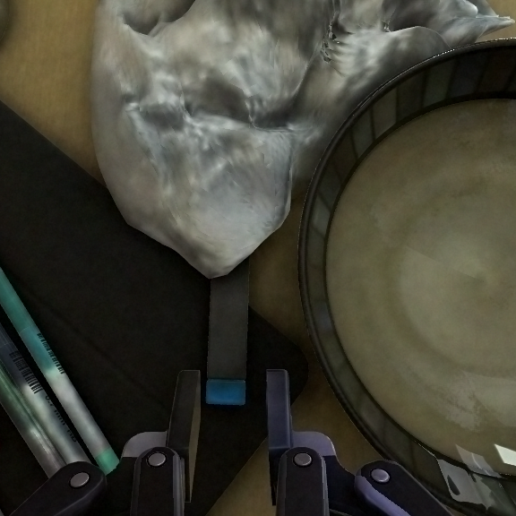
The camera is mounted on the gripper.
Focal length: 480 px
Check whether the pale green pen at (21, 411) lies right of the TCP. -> Nope.
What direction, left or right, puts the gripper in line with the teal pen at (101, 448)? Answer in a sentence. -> With the gripper as reference, the teal pen at (101, 448) sits to the left.
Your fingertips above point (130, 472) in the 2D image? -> Yep.
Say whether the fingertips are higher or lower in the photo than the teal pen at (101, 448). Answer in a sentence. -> The fingertips are higher in the photo.
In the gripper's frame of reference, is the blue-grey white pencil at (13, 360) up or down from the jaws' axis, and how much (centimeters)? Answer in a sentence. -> The TCP, moving up or down in gripper coordinates to center on the blue-grey white pencil at (13, 360), needs to go 1.9cm down.
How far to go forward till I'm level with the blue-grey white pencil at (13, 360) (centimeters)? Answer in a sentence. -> The fingertips would draw level with the blue-grey white pencil at (13, 360) after a forward move of 4.8cm.
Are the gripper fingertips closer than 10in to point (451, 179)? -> Yep.
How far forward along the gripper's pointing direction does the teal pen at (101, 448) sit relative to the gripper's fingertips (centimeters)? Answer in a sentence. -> The forward offset of the teal pen at (101, 448) from the gripper's fingertips along the tool axis is 2.7cm.
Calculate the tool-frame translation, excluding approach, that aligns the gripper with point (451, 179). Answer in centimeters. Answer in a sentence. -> Aligning the claw with point (451, 179) in the end effector's frame takes 11.1cm right and 5.2cm up.
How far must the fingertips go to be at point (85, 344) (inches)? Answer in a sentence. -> The Euclidean distance from the gripper fingertips to point (85, 344) is 3.7in.
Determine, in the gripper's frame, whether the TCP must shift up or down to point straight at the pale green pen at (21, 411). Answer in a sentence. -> In the gripper's own frame, the vertical direction toward the pale green pen at (21, 411) is down.
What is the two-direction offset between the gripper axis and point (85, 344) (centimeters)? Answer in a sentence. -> To line the gripper up with point (85, 344) in its own frame, it should move 7.2cm left and 1.8cm down.
